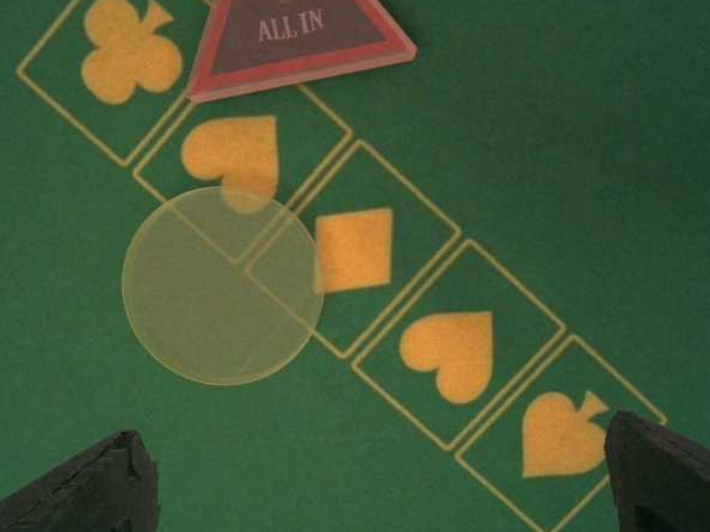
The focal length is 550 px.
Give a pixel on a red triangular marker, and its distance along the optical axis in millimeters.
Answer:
(340,35), 154 millimeters

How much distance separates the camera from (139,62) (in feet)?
0.547

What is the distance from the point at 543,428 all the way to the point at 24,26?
0.203 meters

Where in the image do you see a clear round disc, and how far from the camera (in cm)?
(207,295), 16.5 cm

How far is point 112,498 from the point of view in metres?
0.079

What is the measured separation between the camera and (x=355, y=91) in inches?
6.59

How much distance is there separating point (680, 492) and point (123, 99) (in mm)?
168

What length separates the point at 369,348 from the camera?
177 millimetres

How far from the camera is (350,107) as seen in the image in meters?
0.168

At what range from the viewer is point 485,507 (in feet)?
0.600

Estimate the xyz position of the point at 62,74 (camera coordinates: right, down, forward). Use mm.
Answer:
(-88, -58, 167)

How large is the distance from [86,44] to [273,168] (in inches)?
2.64

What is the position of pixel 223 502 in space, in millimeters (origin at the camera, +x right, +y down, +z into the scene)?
(-43, 78, 183)

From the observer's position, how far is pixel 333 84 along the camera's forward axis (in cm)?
16.7

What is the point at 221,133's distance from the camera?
0.169m

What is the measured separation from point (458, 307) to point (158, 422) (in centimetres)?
10.4
